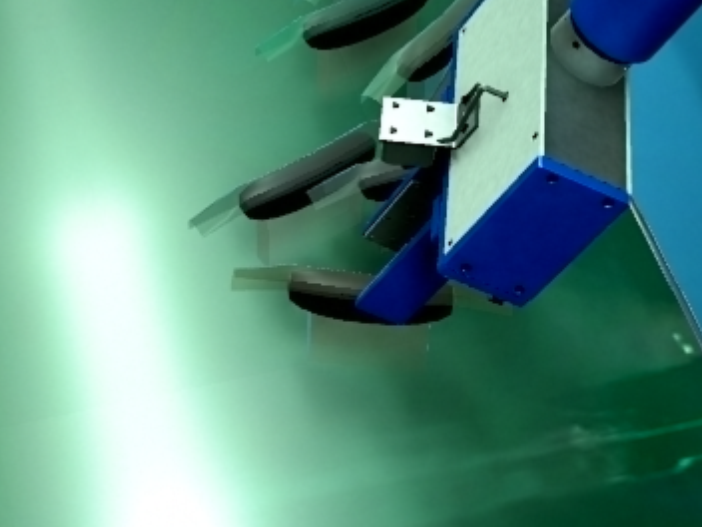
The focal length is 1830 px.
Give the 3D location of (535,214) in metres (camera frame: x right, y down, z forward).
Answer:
(0.076, -0.020, 0.769)

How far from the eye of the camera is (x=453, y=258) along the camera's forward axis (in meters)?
0.795

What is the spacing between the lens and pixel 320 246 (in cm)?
103.7

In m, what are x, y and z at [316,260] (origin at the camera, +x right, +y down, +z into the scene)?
(-0.020, -0.002, 1.031)

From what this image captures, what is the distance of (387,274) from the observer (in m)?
0.886

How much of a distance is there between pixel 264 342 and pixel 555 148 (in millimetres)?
286

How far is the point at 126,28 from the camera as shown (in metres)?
1.144

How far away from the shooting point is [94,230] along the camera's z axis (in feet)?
3.412

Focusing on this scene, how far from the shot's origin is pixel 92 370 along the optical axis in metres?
0.979

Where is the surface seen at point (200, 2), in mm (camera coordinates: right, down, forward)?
(-96, -166, 1160)

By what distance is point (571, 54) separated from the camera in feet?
2.572

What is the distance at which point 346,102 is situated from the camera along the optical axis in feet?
3.635

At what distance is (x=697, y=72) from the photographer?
2.205m
